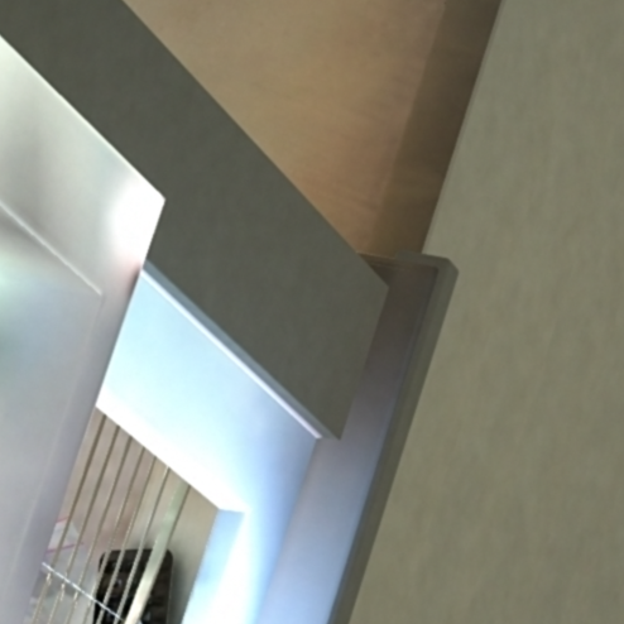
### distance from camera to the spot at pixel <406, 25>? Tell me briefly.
The distance between the lens and the spot at pixel <406, 25> is 8.0 feet.

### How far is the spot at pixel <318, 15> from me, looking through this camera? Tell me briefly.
Relative to the camera, the spot at pixel <318, 15> sits at a depth of 8.1 feet.

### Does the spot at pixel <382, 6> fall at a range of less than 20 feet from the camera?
yes

